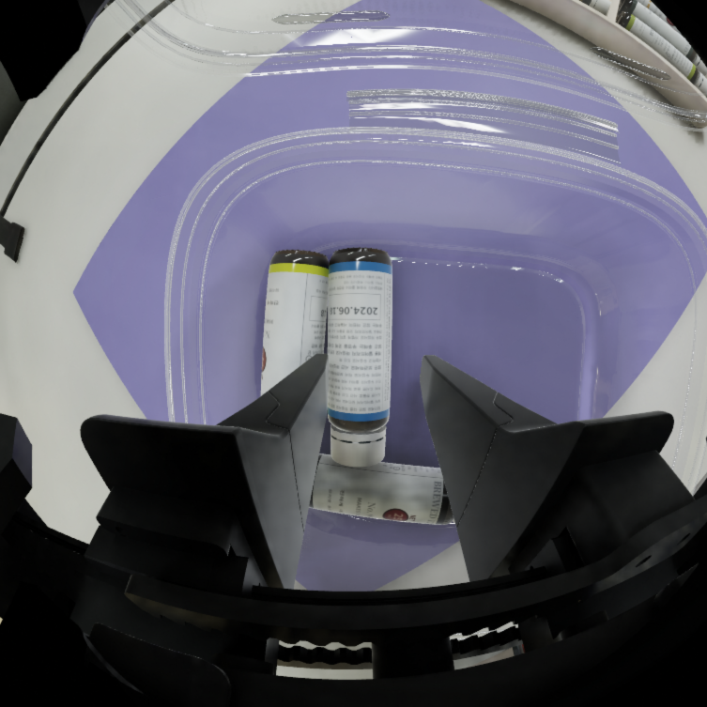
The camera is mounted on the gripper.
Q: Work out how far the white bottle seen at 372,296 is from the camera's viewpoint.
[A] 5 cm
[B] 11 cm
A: B
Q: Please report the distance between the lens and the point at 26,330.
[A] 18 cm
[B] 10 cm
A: A
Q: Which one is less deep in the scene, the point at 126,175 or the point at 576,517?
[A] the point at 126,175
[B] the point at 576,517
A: B
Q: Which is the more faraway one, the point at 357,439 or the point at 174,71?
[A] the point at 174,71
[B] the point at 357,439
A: A
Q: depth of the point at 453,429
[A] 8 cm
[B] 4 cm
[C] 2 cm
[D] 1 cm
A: A
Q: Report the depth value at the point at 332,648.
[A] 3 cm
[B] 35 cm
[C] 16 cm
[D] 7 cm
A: C
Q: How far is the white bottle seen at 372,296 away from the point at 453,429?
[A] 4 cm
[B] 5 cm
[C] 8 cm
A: B
